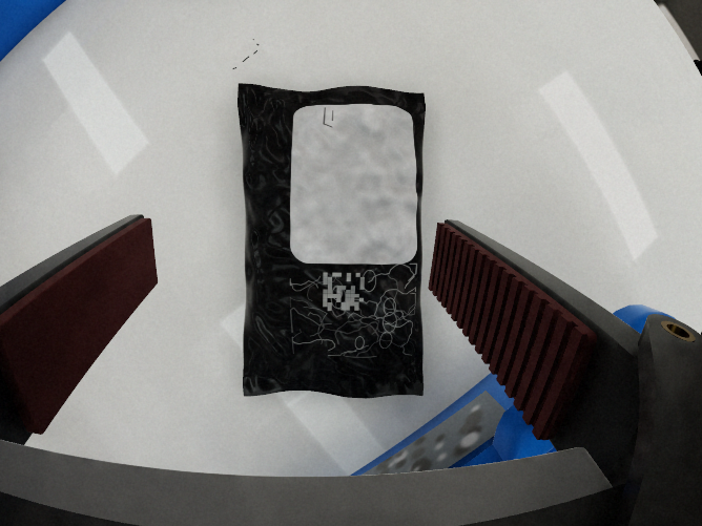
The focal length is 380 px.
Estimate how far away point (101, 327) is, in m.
0.077
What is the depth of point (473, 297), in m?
0.084
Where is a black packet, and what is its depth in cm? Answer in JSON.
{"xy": [347, 333], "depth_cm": 15.2}
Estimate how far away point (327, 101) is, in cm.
15.1
